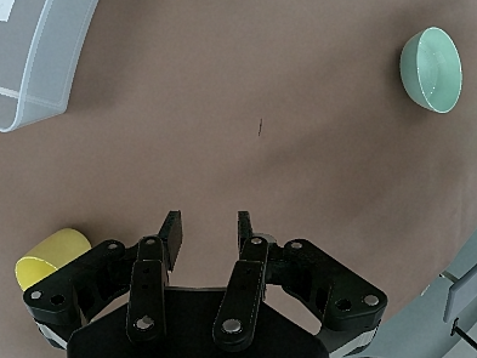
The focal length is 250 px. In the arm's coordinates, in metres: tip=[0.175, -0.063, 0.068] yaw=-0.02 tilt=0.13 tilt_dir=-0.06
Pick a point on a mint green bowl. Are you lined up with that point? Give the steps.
Mint green bowl: pixel (420, 62)
Where the gripper would land: (203, 176)
Error right in the image ≈ 0.318 m
Error up in the image ≈ 0.141 m
Image right, in the arm's axes = (cos(yaw), sin(yaw)) = (cos(-0.02), sin(-0.02)) = (1.000, -0.020)
Image up, in the arm's axes = (-sin(yaw), cos(yaw)) = (0.020, 1.000)
Move = error right × image right + error up × image up = 0.318 × (1.000, -0.020) + 0.141 × (0.020, 1.000) = (0.321, 0.135) m
Target = tip + move = (0.175, -0.063) + (0.321, 0.135) = (0.496, 0.072) m
Distance to move = √(0.321² + 0.135²) = 0.348 m
Lined up (within 0.02 m)? 0.348 ≥ 0.02, so no
